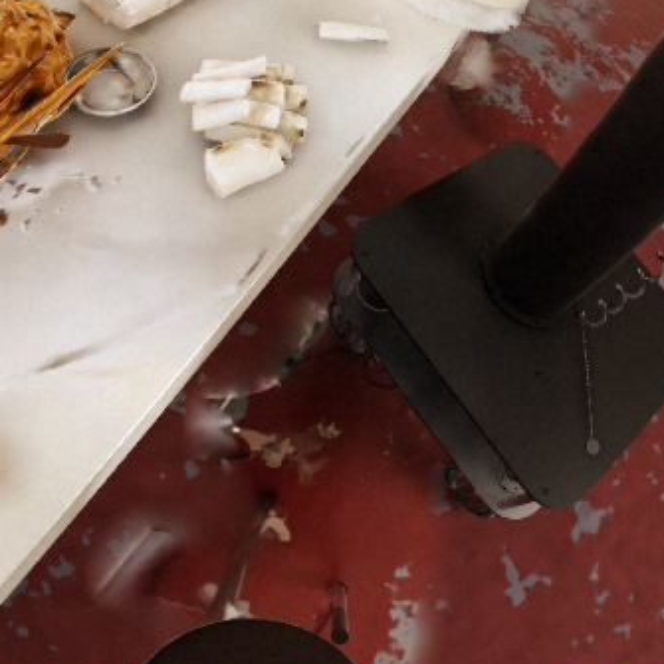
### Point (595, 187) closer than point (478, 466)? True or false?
true

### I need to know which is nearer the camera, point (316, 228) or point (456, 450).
point (456, 450)

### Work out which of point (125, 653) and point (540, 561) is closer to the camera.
point (125, 653)

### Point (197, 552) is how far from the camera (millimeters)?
around 1141 mm

